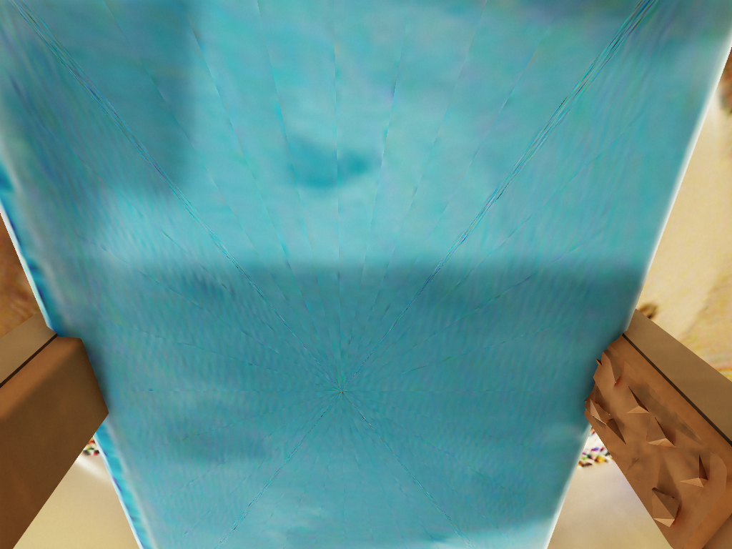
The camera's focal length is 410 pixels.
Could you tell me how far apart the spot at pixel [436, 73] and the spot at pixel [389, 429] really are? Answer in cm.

4.3 cm

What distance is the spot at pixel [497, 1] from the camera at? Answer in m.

0.033 m

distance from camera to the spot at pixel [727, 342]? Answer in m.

0.090 m

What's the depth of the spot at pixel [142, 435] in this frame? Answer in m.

0.055 m

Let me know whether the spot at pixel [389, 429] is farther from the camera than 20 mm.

Yes

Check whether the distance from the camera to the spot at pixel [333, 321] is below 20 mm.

No

